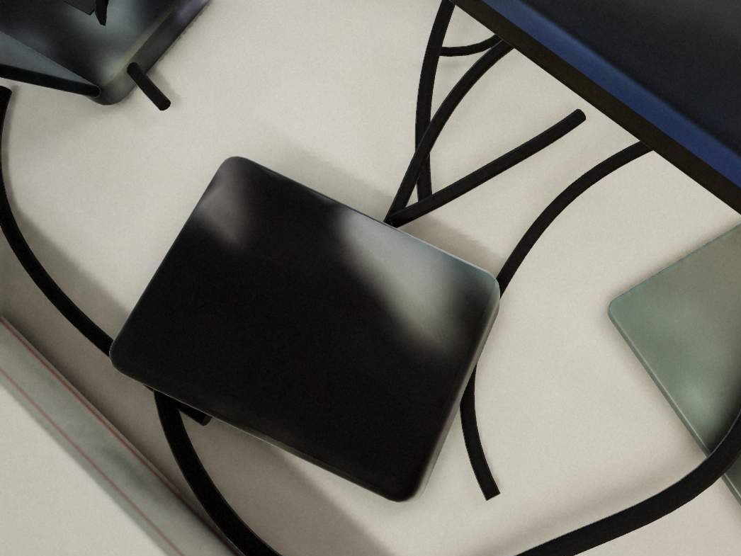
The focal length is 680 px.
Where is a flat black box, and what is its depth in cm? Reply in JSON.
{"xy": [365, 380], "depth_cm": 22.2}
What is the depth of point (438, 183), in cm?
27.9
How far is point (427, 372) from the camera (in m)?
0.23
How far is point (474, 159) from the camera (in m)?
0.28
